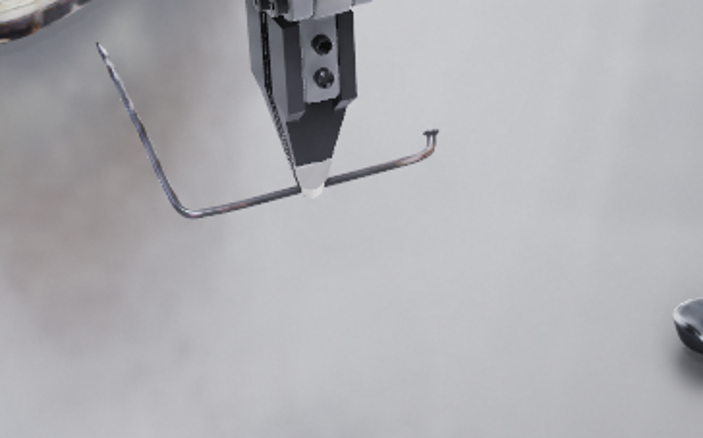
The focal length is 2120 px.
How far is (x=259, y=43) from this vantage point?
0.568 metres

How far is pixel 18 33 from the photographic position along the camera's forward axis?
2.472 feet

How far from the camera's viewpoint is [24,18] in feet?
2.467

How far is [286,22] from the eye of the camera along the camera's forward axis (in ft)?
1.804

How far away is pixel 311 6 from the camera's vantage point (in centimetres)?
53.3

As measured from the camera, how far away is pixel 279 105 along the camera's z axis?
0.567 m

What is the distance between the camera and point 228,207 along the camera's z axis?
58.3 cm

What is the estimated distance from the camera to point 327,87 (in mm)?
558
